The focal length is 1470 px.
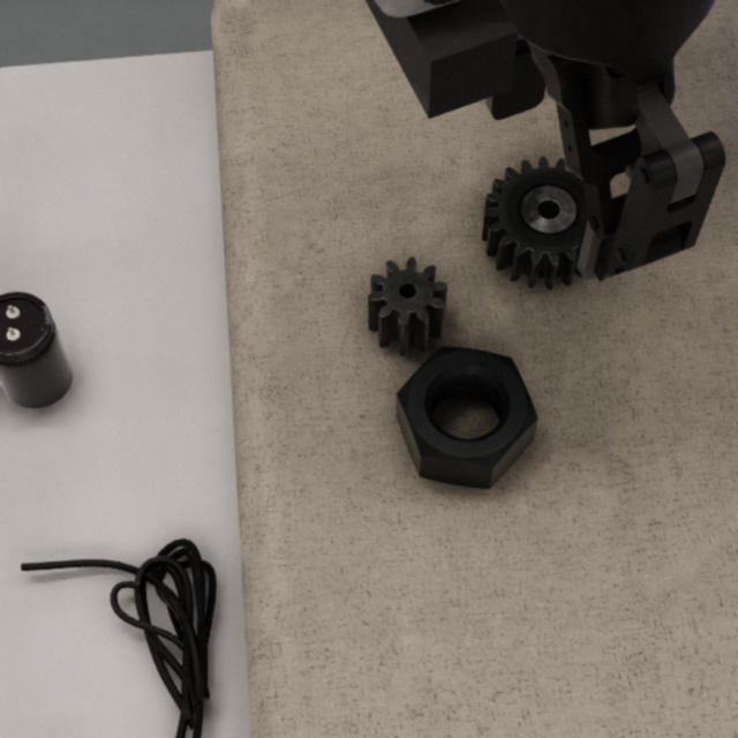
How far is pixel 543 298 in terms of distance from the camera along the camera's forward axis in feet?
1.908

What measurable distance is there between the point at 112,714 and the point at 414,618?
12.5cm

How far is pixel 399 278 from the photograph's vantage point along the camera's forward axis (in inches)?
21.91

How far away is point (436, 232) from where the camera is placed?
23.47 inches

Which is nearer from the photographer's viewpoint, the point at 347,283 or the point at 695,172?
the point at 695,172

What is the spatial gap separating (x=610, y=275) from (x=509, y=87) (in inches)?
5.48

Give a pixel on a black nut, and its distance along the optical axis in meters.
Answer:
(412, 407), 0.533 meters

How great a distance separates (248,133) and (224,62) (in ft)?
0.132

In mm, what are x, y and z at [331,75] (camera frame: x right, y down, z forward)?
(-16, -127, 633)

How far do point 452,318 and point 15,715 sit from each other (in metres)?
0.226

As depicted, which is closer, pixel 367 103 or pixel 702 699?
pixel 702 699

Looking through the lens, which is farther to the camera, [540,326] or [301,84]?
[301,84]

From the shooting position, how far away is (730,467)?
0.548 metres

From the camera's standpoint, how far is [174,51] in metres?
1.609

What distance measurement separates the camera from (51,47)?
1.613 m

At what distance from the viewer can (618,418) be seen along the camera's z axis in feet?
1.829

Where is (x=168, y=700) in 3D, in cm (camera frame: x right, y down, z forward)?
(-7.6, 12.6, 55.7)

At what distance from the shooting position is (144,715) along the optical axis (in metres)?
0.555

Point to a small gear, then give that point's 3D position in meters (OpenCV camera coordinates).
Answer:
(404, 292), at (0.013, -0.029, 0.561)
